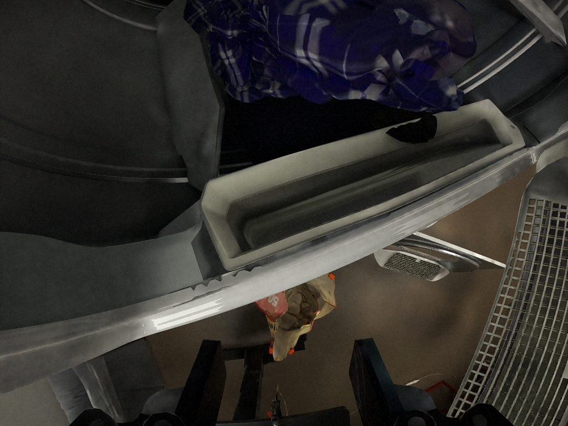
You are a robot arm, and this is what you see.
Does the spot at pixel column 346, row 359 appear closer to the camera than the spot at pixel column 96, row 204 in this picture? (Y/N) N
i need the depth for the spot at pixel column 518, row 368 134 millimetres
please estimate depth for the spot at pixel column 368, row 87 173 millimetres
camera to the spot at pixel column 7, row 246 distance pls 74 millimetres
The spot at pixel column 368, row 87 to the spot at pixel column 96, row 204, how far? 260 millimetres
